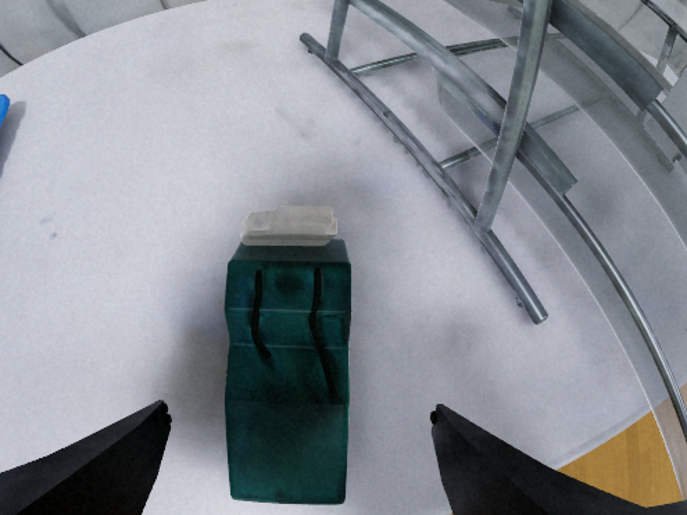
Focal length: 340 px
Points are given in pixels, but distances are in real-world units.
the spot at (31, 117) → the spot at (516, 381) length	41 centimeters
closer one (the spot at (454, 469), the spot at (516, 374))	the spot at (454, 469)
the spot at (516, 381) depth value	15 centimeters
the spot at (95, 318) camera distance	14 centimeters
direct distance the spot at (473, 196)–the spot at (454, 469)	16 centimeters
